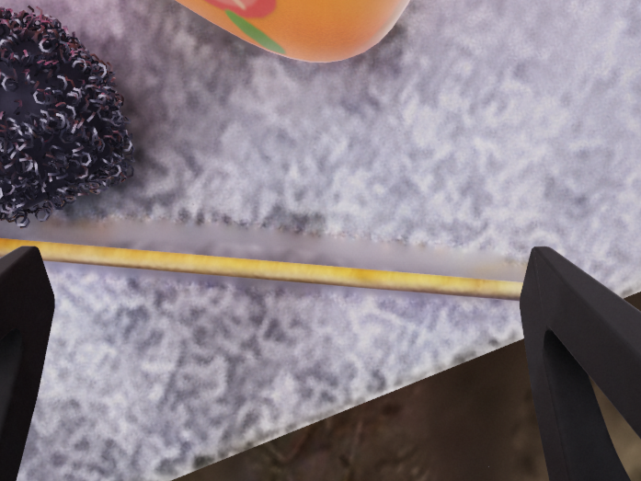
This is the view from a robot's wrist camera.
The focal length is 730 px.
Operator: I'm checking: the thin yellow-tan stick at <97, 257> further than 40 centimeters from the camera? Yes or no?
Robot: no
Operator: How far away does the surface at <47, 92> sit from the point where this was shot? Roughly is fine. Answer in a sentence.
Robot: Judging by eye, the surface at <47, 92> is 20 centimeters from the camera.
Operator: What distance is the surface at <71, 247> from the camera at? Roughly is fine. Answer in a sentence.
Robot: The surface at <71, 247> sits 22 centimeters from the camera.
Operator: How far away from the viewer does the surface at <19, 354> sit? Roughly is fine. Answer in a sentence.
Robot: The surface at <19, 354> appears at a camera distance of 12 centimeters.
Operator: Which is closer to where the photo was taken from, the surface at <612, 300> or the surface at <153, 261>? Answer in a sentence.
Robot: Looking at the surface at <612, 300> and the surface at <153, 261>, the camera sits closer to the surface at <612, 300>.
